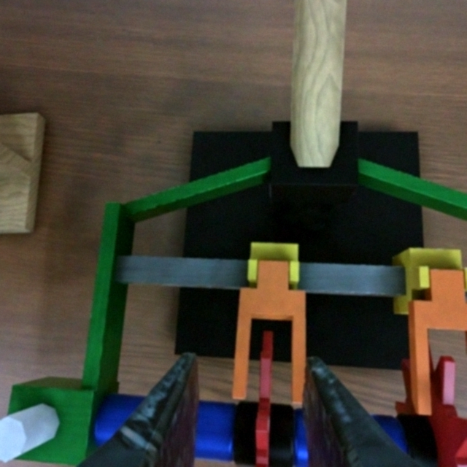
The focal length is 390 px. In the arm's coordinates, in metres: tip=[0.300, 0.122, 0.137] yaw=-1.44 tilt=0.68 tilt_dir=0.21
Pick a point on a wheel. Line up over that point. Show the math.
Wheel: at (257, 433)
Spot straight below the gripper: (267, 341)
Gap right in the image ~ 0.000 m
Gap up in the image ~ -0.023 m
Image right, in the arm's axes = (cos(yaw), sin(yaw)) = (cos(-1.44), sin(-1.44)) = (0.130, -0.991)
Image up, in the arm's axes = (-sin(yaw), cos(yaw)) = (0.991, 0.130)
Move = gap right * image right + gap up * image up = 0.000 * (0.130, -0.991) + (-0.023) * (0.991, 0.130) = (-0.023, -0.003) m
Target = tip + move = (0.300, 0.122) + (-0.023, -0.003) = (0.277, 0.119) m
Length of the move = sqrt((-0.023)**2 + (-0.003)**2) = 0.023 m
Lined up before moving (within 0.02 m)? 0.023 >= 0.02, so no
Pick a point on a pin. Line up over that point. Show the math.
Pin: at (12, 426)
Spot straight below the gripper: (267, 341)
Gap right in the image ~ -0.087 m
Gap up in the image ~ -0.025 m
Image right, in the arm's axes = (cos(yaw), sin(yaw)) = (cos(-1.44), sin(-1.44)) = (0.130, -0.991)
Image up, in the arm's axes = (-sin(yaw), cos(yaw)) = (0.991, 0.130)
Move = gap right * image right + gap up * image up = -0.087 * (0.130, -0.991) + (-0.025) * (0.991, 0.130) = (-0.036, 0.083) m
Target = tip + move = (0.300, 0.122) + (-0.036, 0.083) = (0.264, 0.205) m
Length of the move = sqrt((-0.036)**2 + 0.083**2) = 0.090 m
Lined up before moving (within 0.02 m)? 0.090 >= 0.02, so no
